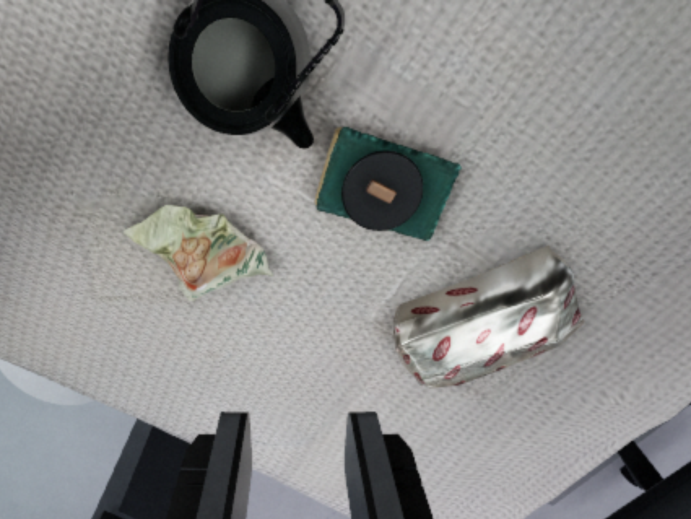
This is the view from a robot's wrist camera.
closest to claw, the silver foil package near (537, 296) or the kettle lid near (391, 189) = The kettle lid
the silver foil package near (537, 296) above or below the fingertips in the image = Above
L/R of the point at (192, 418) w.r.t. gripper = Left
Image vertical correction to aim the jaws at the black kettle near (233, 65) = Up
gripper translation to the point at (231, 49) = Left 4.5 cm, up 8.0 cm, forward 29.3 cm
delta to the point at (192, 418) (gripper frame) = Left 11.1 cm, down 27.0 cm, forward 29.8 cm
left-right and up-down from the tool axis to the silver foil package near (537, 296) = Right 19.7 cm, down 9.5 cm
